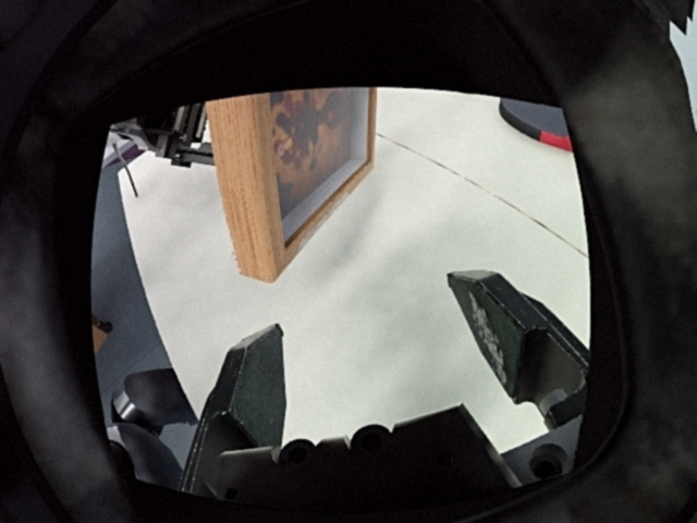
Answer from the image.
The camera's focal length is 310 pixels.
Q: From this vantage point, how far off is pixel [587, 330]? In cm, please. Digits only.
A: 23.3
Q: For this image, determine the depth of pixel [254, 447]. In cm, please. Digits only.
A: 7.1
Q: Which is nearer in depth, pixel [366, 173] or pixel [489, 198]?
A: pixel [366, 173]
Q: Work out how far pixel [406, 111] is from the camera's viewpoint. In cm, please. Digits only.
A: 49.3
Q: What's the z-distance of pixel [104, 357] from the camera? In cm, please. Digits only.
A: 120.8
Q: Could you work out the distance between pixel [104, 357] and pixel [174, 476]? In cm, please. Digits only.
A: 138.9
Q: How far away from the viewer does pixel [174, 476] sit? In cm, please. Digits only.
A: 29.7
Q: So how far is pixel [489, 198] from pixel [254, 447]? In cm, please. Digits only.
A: 36.1
